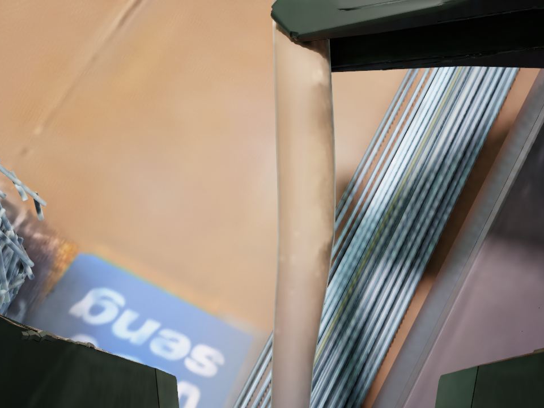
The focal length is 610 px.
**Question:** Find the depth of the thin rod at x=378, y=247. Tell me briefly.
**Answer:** Maybe 10.6 inches.

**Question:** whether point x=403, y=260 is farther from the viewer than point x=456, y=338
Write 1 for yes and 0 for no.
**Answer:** 1

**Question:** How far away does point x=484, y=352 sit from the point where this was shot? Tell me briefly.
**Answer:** Point x=484, y=352 sits about 8.3 inches away.

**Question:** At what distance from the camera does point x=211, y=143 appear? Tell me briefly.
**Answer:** 11.4 inches from the camera.

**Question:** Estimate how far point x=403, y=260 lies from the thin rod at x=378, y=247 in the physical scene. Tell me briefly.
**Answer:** Just about 0.5 inches.

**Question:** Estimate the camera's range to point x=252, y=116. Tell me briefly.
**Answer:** Maybe 11.5 inches.

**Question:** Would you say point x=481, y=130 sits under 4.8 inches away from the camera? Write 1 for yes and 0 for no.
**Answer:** 0

